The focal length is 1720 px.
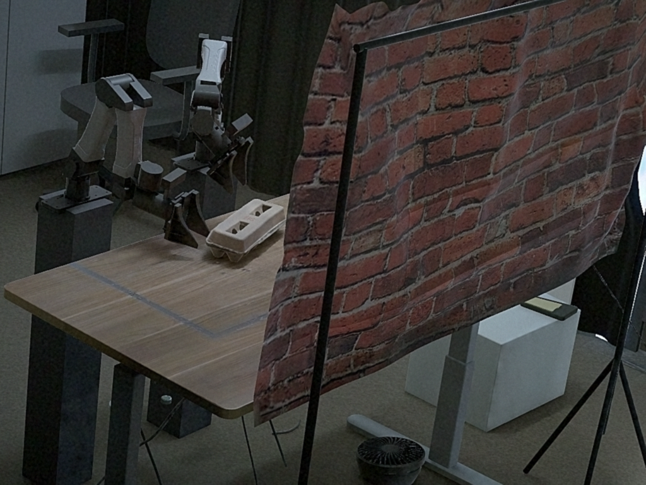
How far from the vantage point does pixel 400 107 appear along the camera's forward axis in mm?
3735

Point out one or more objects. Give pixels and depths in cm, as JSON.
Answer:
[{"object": "egg carton", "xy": [252, 218], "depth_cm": 443.1}, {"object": "floor fan", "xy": [393, 461], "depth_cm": 506.9}]

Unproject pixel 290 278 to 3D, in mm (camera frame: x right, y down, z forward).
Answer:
(-69, 75, 3644)

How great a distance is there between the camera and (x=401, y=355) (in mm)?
4098

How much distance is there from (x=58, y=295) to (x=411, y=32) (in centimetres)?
110.7

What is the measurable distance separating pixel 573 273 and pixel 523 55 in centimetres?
83.7

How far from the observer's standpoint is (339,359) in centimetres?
391.0

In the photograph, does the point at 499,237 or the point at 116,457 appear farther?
the point at 499,237

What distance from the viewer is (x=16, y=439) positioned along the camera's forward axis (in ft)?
16.72

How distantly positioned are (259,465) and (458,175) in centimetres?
147.9

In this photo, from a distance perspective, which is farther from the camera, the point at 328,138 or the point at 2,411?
the point at 2,411

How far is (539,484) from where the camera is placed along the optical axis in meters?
5.23

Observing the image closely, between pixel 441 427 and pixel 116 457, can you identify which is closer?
pixel 116 457

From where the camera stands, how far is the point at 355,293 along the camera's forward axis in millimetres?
3810

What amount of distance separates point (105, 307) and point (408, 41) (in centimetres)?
96.7

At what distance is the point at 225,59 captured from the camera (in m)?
4.67

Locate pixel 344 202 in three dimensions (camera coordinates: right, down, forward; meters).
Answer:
(0.045, -0.082, 3.539)

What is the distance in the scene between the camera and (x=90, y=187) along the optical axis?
183.40 inches
